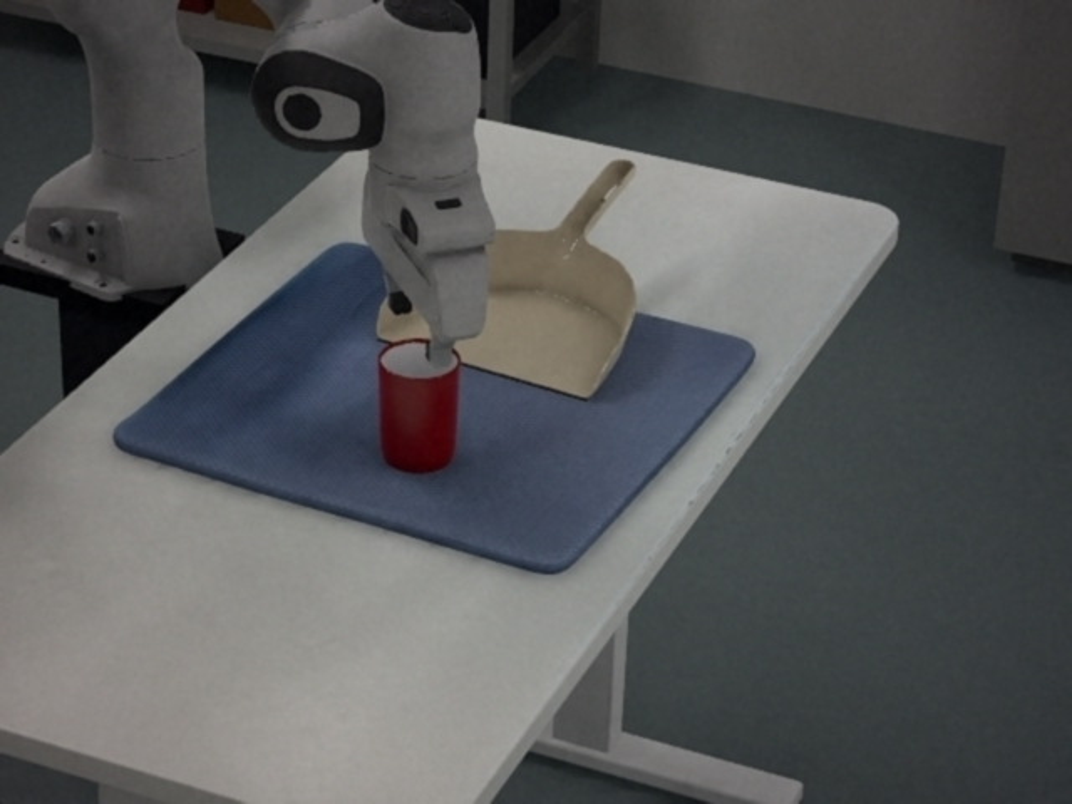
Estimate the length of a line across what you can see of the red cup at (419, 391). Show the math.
Physical size ≈ 11.5 cm
Endpoints: (419, 338), (419, 474)
Apparent size = 474 - 338 = 136 px
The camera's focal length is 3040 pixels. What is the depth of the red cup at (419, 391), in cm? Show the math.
Distance from the camera = focal length · physical size / apparent size = 3040 · 11.5 / 136 = 257.1 cm
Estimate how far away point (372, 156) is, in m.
2.422
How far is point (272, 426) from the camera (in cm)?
261.6
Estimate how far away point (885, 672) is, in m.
3.608
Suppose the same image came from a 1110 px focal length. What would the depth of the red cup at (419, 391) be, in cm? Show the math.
Distance from the camera = focal length · physical size / apparent size = 1110 · 11.5 / 136 = 93.9 cm
